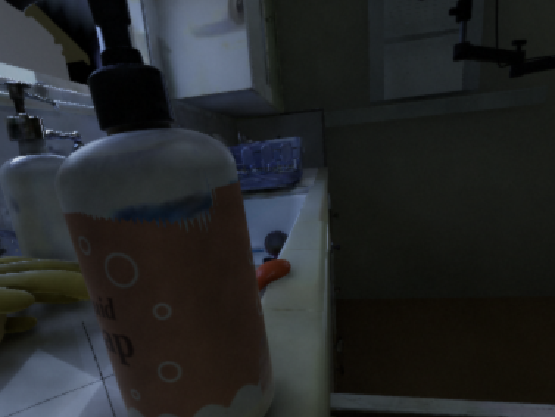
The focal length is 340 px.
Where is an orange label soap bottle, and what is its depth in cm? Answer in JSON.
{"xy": [198, 360], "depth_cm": 11.9}
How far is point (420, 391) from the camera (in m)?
1.414
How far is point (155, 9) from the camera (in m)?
1.174
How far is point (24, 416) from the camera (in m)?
0.169
